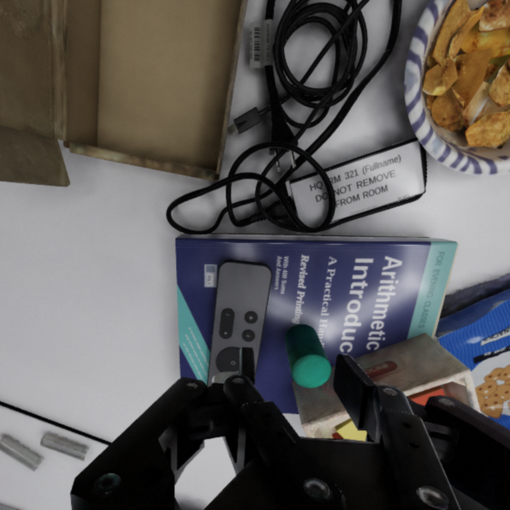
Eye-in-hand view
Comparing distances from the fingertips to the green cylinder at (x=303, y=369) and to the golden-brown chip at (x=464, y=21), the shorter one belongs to the green cylinder.
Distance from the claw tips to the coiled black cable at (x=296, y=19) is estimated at twenty-four centimetres.
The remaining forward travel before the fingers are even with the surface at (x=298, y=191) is eleven centimetres.
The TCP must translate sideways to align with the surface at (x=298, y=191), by two centimetres right.
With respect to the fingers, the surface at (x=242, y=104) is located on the left.
